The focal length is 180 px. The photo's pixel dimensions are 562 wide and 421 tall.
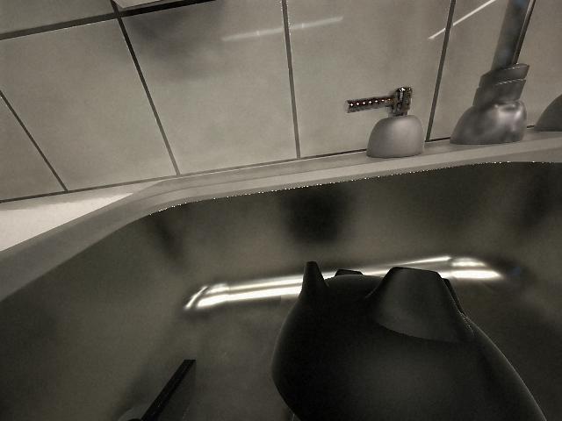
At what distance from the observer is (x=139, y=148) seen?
28.1cm

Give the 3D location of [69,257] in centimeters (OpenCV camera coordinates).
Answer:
(-13.1, 2.9, 11.1)

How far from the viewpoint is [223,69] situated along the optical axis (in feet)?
0.79

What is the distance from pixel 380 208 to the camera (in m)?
0.18

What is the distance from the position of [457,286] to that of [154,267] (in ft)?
1.00

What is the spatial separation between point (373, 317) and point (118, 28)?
39.4 cm

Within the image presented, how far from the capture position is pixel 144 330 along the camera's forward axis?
148 mm

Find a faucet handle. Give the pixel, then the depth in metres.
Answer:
[398, 101], 0.181 metres

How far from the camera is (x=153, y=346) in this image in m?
0.15

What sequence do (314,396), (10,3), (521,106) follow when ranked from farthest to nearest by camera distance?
(10,3), (521,106), (314,396)

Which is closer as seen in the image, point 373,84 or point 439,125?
point 373,84

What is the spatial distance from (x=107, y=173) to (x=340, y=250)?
0.38 metres

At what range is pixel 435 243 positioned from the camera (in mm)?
197

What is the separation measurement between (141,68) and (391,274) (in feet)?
1.18

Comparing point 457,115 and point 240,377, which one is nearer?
point 240,377

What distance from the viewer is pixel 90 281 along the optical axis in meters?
0.12

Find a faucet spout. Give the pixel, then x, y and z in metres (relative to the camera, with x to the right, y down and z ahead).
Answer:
(513, 46), at (0.217, -0.153, 0.166)

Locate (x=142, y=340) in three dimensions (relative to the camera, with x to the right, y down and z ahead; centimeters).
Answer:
(-11.3, 10.6, 14.5)

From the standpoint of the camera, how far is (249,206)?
182 mm
